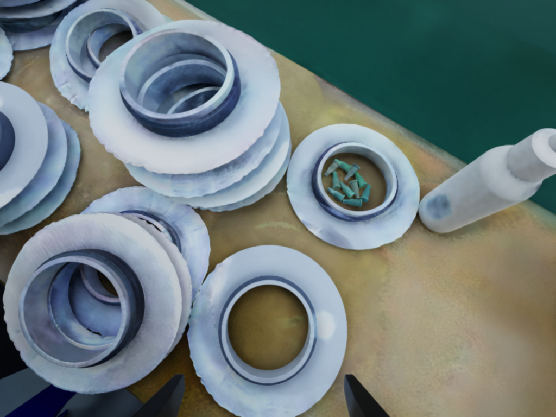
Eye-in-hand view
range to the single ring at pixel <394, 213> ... 18.7 cm
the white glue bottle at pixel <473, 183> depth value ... 13.8 cm
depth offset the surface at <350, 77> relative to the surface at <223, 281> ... 8.7 cm
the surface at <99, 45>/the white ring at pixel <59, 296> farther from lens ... the surface at <99, 45>
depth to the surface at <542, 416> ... 15.9 cm
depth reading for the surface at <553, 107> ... 25.6 cm
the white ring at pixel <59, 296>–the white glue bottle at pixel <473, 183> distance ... 27.1 cm
